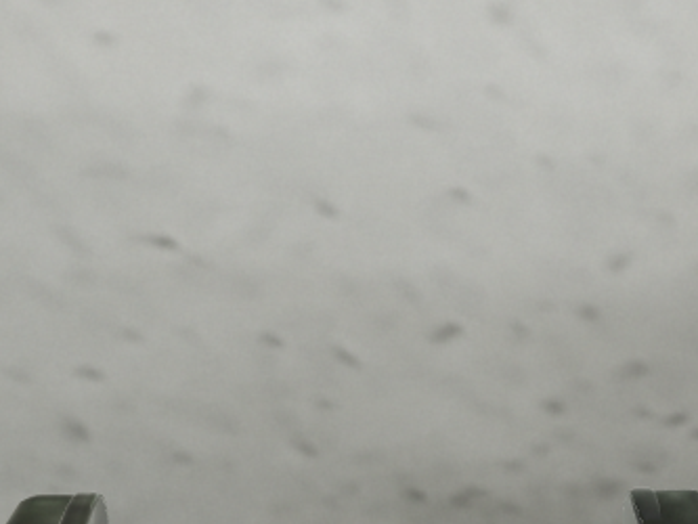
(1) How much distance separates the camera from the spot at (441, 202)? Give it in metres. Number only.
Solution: 0.161
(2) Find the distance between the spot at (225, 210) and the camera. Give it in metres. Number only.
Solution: 0.163
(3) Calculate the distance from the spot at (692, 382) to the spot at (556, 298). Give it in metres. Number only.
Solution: 0.019
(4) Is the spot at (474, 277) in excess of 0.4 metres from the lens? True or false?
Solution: false
